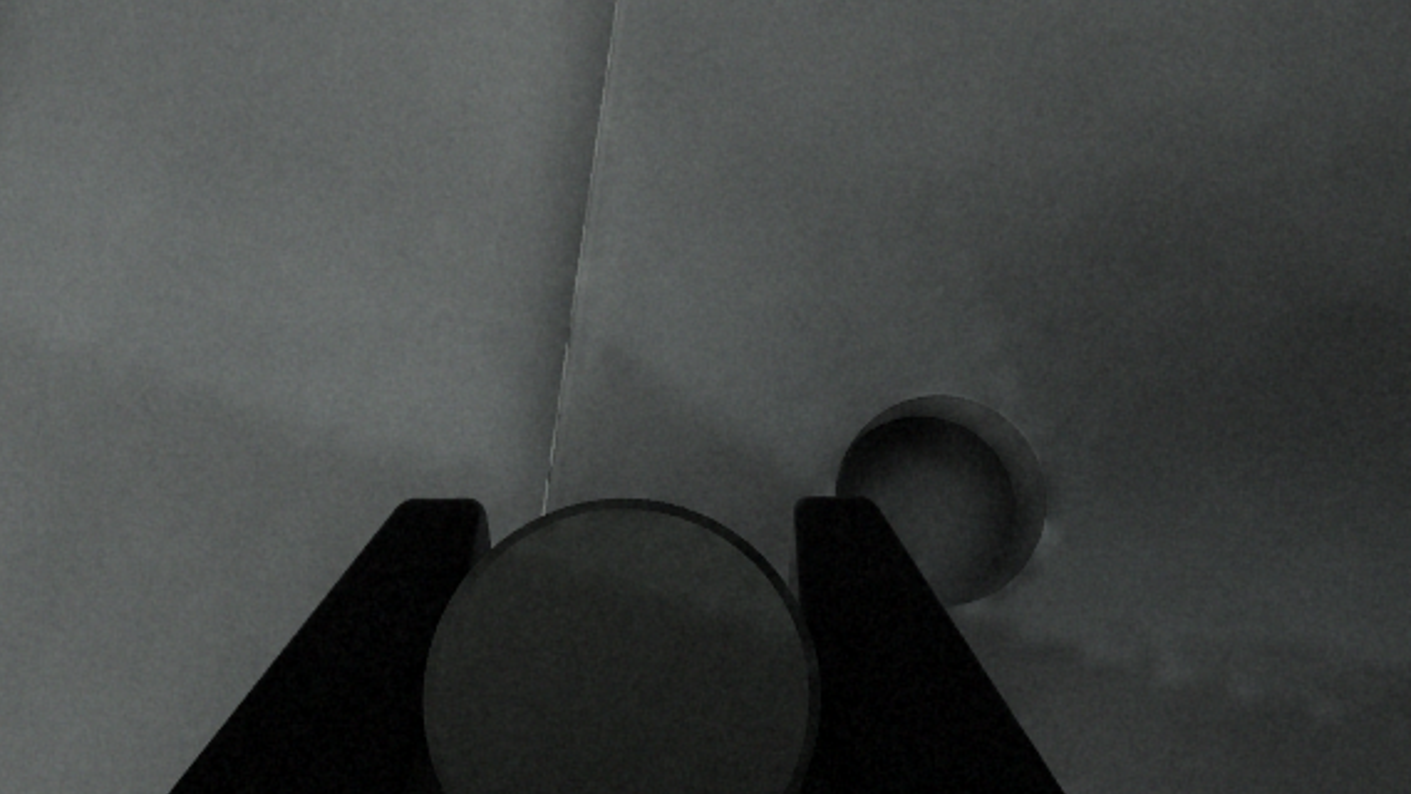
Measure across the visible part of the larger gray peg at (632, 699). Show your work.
Real span ≈ 1.6 cm
Edges: (424, 699), (820, 699)
Span in pixels = 820 - 424 = 396 px
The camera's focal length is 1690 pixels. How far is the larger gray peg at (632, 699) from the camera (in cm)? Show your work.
Distance from the camera = focal length · real span / span in pixels = 1690 · 1.6 / 396 = 6.8 cm
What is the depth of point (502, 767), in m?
0.067
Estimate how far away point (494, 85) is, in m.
0.154
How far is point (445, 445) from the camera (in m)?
0.150
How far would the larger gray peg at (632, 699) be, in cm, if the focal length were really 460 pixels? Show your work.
Distance from the camera = focal length · real span / span in pixels = 460 · 1.6 / 396 = 1.9 cm
